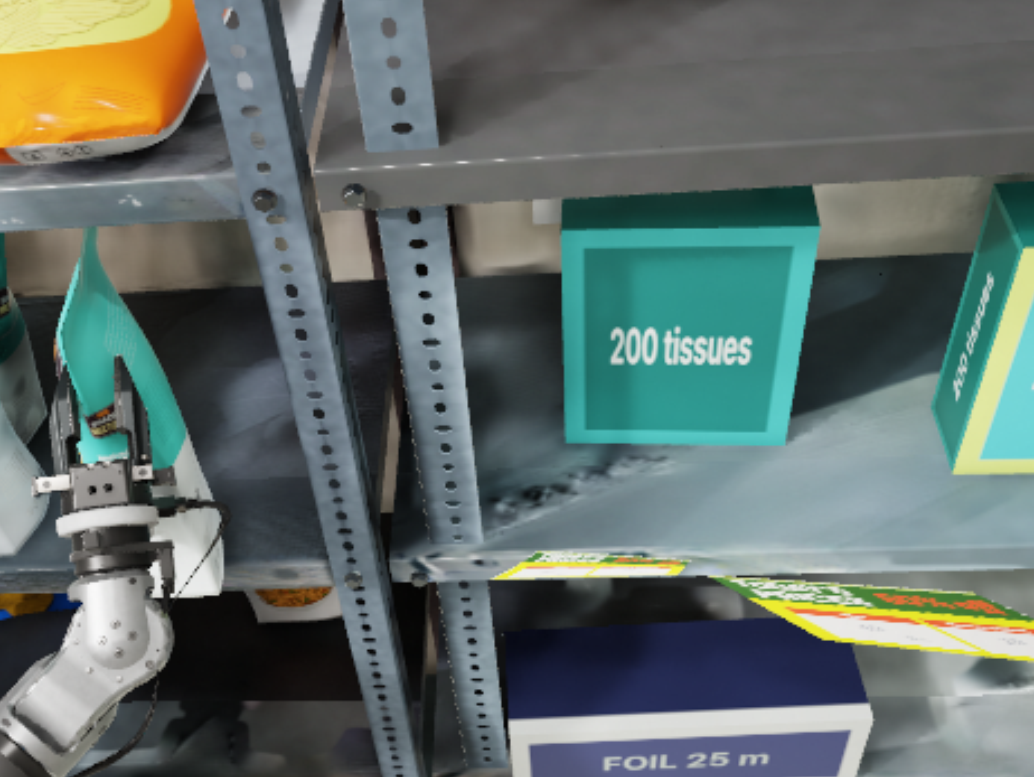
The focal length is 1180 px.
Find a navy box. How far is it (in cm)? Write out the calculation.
Pixel: (721, 695)
Opposite edges: (508, 714), (865, 698)
Size in the image = √((865 - 508)² + (714 - 698)²) = 357 px
True size ≈ 34.1 cm
Depth = focal length · true size / size in the image = 1180 · 34.1 / 357 = 112.7 cm
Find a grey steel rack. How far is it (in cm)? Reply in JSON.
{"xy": [339, 413], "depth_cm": 85.9}
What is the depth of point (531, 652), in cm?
119.8
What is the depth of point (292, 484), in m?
1.06
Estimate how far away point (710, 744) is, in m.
1.14
